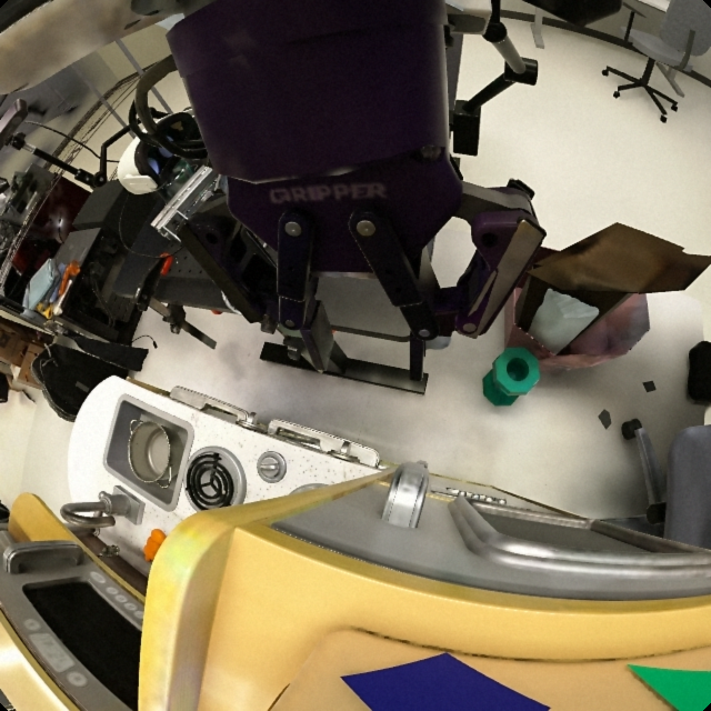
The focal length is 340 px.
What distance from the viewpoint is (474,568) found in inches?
3.79

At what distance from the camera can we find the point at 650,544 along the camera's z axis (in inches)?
5.22

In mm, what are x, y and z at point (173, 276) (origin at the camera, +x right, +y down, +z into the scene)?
(-304, -133, 508)

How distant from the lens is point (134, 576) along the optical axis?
0.491 metres

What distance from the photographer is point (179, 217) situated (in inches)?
20.39

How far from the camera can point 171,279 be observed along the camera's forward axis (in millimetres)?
523

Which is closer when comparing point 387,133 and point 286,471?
point 387,133

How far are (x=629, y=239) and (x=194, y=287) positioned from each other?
0.860 meters

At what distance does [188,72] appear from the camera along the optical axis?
0.176ft

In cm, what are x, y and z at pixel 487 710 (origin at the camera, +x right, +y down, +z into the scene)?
(2.3, 6.1, 3.3)

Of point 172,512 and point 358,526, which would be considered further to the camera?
point 172,512

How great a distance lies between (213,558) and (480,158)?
67.30 inches

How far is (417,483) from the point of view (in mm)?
155

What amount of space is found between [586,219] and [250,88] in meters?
1.569

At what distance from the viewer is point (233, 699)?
6.3cm

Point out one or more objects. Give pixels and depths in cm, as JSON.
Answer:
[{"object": "brown carton", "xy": [620, 262], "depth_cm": 53.3}, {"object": "packing paper", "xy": [550, 321], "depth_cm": 72.5}, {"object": "silver metal pot", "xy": [150, 462], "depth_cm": 65.1}]

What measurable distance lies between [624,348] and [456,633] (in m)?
1.016

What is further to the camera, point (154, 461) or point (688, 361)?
point (688, 361)
